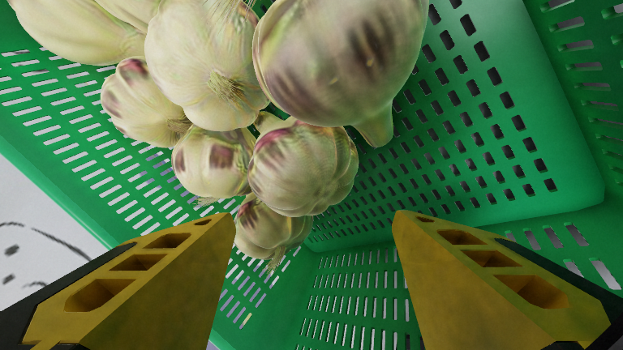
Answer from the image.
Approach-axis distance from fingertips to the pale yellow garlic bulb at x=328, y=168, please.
0.7 cm
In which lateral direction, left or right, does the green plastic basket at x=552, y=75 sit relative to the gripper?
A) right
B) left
A
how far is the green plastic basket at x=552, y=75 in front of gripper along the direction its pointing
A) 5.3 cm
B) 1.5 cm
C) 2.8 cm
B
